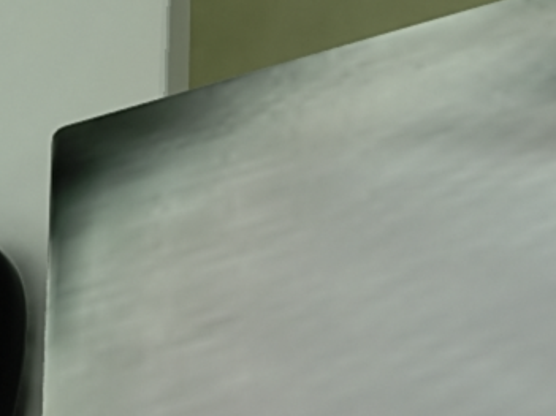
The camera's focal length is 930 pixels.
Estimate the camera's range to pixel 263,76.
0.135 m

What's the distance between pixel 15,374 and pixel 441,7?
1.062 m

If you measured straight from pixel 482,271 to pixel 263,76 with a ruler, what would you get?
0.047 m

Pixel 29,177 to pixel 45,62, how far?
0.054 m

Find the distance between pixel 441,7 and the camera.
1.260 m

